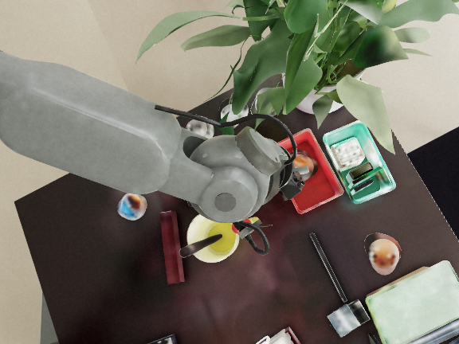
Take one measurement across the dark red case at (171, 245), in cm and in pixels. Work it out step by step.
Physical size ≈ 14.5 cm
Edges: (167, 211), (176, 283)
Size in the image = √((176 − 167)² + (283 − 211)²) = 73 px
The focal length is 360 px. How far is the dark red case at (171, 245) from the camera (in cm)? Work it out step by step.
Distance from the camera = focal length × physical size ÷ size in the image = 360 × 14.5 ÷ 73 = 71.5 cm
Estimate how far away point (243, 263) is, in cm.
74.0
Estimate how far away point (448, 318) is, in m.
0.623
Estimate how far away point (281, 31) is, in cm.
53.7
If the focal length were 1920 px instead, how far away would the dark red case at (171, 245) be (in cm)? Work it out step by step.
Distance from the camera = focal length × physical size ÷ size in the image = 1920 × 14.5 ÷ 73 = 381.4 cm
